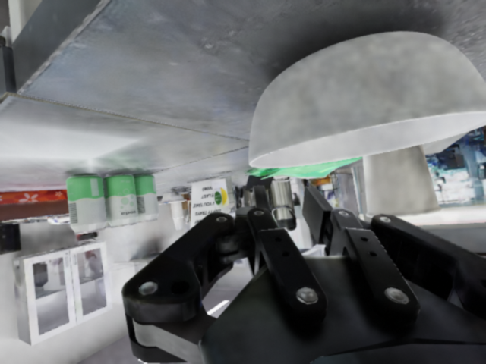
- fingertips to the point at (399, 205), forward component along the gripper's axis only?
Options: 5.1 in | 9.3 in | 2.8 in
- 5.1 in
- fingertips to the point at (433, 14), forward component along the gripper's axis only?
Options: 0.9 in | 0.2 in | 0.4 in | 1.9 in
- 0.9 in
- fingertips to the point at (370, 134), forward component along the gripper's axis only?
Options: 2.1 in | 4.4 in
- 4.4 in
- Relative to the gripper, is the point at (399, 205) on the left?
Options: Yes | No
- No
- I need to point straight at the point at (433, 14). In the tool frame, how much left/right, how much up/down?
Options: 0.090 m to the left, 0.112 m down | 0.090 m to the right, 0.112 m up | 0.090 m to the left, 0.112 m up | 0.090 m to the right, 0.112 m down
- 0.090 m to the right, 0.112 m up
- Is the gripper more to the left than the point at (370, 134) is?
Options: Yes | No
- Yes
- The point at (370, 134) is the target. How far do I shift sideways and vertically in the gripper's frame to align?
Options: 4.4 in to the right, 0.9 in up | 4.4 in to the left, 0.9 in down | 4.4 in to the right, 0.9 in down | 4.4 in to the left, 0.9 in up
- 4.4 in to the right, 0.9 in up
